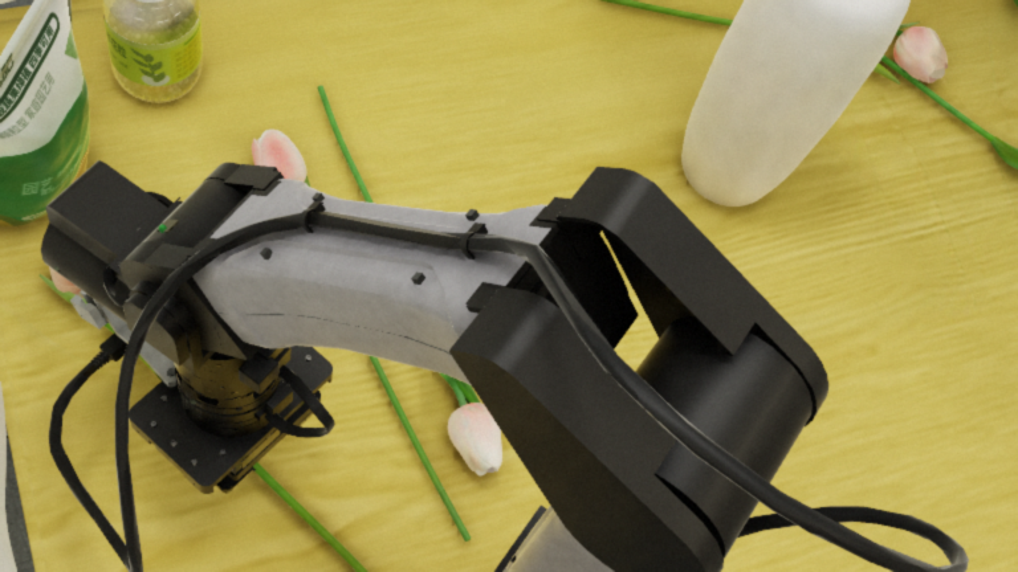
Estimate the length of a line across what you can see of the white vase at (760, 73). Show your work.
Real span ~ 9.4 cm
Endpoints: (717, 50), (839, 116)
Span in pixels = sqrt((839 - 717)**2 + (116 - 50)**2) = 139 px
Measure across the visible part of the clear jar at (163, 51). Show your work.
Real span ~ 6.4 cm
Endpoints: (108, 51), (202, 51)
Span in pixels = 202 - 108 = 94 px
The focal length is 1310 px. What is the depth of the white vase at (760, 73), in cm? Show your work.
Depth = focal length * real span / span in pixels = 1310 * 9.4 / 139 = 88.6 cm
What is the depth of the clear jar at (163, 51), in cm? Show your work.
Depth = focal length * real span / span in pixels = 1310 * 6.4 / 94 = 89.2 cm
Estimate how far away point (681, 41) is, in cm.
106.4
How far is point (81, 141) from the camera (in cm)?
85.9
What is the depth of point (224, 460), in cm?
72.4
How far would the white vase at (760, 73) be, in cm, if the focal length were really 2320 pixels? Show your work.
Depth = focal length * real span / span in pixels = 2320 * 9.4 / 139 = 156.9 cm
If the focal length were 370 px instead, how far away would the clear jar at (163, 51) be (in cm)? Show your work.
Depth = focal length * real span / span in pixels = 370 * 6.4 / 94 = 25.2 cm
